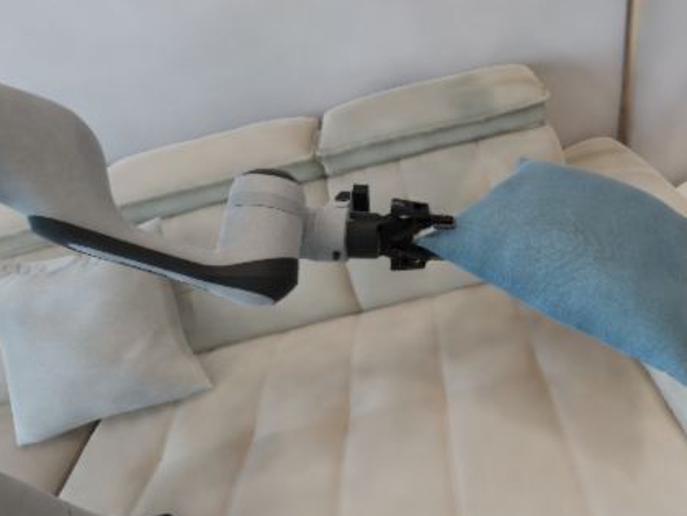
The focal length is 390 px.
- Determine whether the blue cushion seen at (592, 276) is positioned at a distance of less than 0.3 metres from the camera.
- No.
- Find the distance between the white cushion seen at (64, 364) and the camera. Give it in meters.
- 1.018 metres.
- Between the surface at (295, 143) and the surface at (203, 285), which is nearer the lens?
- The surface at (203, 285).
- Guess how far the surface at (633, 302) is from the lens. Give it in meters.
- 0.442 metres.
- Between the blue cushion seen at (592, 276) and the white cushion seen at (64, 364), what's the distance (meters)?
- 1.045 metres.
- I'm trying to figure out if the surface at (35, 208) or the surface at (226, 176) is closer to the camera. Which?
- The surface at (35, 208).
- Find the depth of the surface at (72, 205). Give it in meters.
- 0.468 metres.
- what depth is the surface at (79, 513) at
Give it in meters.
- 0.718 metres.
